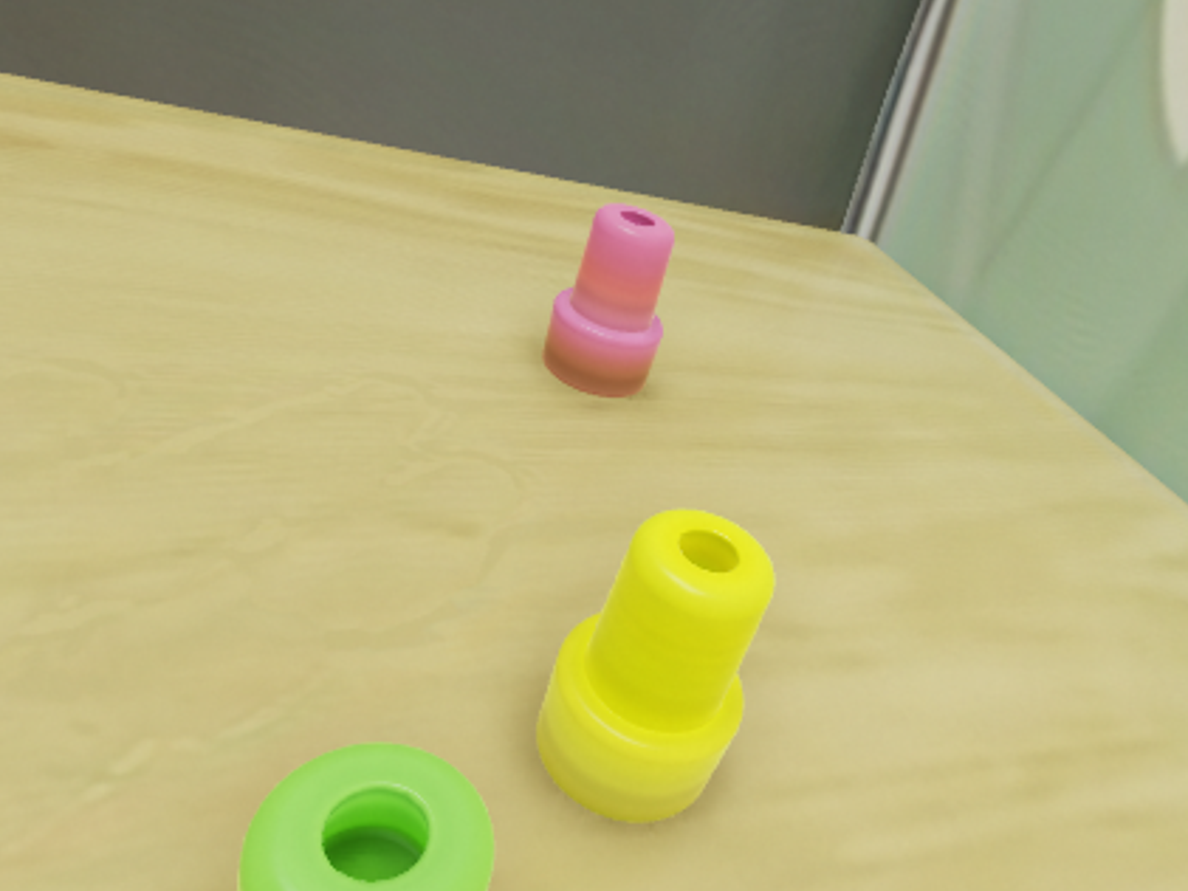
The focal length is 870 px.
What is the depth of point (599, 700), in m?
0.110
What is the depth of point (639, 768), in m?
0.108
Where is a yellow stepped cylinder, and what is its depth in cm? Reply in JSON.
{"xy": [670, 601], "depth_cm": 9.8}
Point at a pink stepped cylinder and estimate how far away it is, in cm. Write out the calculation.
Pixel: (613, 291)
Opposite edges: (589, 394), (636, 206)
Size in the image = sqrt((636 - 589)**2 + (394 - 206)**2) = 194 px
Real size ~ 4.3 cm
Distance = focal length * real size / size in the image = 870 * 4.3 / 194 = 19.3 cm
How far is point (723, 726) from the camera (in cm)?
11.3
